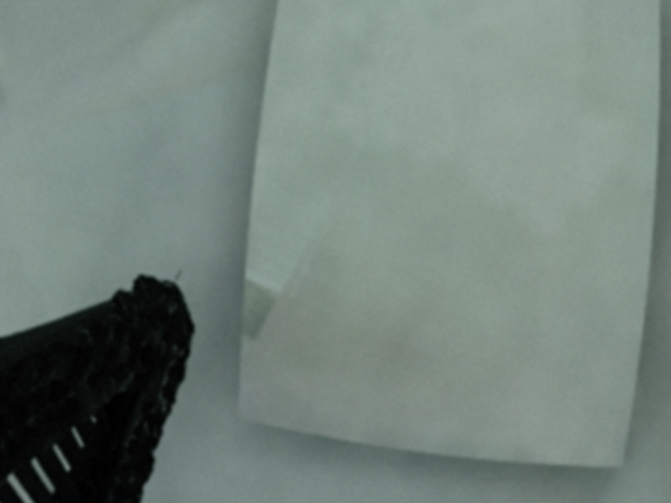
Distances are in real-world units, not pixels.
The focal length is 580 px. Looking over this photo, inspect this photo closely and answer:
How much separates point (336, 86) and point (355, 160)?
1.5cm

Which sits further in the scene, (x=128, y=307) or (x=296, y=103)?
(x=296, y=103)

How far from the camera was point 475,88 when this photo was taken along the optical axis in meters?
0.104

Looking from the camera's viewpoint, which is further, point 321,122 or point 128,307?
point 321,122

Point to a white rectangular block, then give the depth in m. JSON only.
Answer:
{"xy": [466, 218], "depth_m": 0.107}

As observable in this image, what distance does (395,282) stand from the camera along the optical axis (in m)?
0.110

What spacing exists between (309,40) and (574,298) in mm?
72

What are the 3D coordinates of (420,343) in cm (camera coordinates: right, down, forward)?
(1.6, 1.8, 11.1)

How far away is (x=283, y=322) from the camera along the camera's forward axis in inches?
4.55

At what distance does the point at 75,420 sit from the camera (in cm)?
7.5

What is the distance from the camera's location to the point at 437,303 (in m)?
0.109

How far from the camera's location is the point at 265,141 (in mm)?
113

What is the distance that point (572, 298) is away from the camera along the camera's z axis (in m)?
0.104

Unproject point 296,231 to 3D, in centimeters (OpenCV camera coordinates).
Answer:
(-0.8, -0.4, 11.3)

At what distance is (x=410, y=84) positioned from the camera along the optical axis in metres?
0.107

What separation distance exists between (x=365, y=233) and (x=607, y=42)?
6.0cm

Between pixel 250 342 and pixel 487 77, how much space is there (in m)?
0.070
